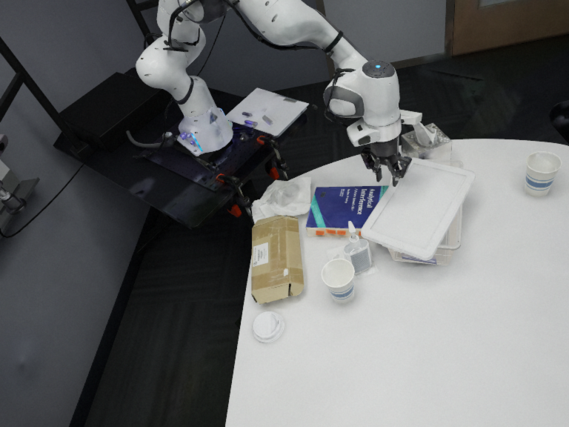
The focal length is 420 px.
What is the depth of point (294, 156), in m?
2.756
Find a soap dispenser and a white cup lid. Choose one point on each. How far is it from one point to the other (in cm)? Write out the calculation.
Soap dispenser: at (358, 252), depth ~ 113.1 cm
White cup lid: at (261, 325), depth ~ 114.6 cm
Difference across the image ~ 33.1 cm
Depth difference = 114.6 - 113.1 = 1.5 cm
Total distance = sqrt(difference across the image**2 + depth difference**2) = sqrt(33.1**2 + 1.5**2) = 33.1 cm
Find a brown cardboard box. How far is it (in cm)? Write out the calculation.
Location: (274, 239)
Edge pixels: (251, 261), (301, 256)
Span in the image = sqrt((301 - 251)**2 + (261 - 256)**2) = 50 px
Physical span ~ 15.2 cm
Distance = focal length * physical span / span in the image = 420 * 15.2 / 50 = 127.7 cm
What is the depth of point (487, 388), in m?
0.928
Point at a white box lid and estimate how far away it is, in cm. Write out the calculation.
Location: (433, 201)
Edge pixels: (388, 187), (451, 223)
Span in the image = sqrt((451 - 388)**2 + (223 - 187)**2) = 73 px
Physical span ~ 21.1 cm
Distance = focal length * physical span / span in the image = 420 * 21.1 / 73 = 121.4 cm
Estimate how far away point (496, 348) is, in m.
0.979
